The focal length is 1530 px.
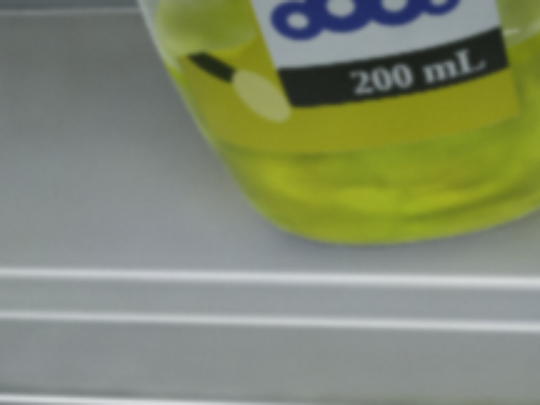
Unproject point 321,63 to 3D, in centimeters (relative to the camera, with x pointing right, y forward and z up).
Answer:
(0.8, 25.2, 2.3)

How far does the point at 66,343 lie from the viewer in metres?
0.319

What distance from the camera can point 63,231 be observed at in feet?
1.065

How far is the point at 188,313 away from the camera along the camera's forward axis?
0.313 metres

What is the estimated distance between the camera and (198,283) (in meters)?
0.310

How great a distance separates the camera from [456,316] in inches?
11.62

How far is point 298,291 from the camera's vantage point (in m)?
0.303

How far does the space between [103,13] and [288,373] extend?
0.106 metres

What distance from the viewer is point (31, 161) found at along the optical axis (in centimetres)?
33.8

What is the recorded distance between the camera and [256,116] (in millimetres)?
267

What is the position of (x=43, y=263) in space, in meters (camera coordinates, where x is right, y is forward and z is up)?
(-0.046, 0.321, -0.012)

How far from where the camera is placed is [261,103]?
0.263m

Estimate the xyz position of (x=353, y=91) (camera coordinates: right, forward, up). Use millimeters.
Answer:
(14, 257, 19)
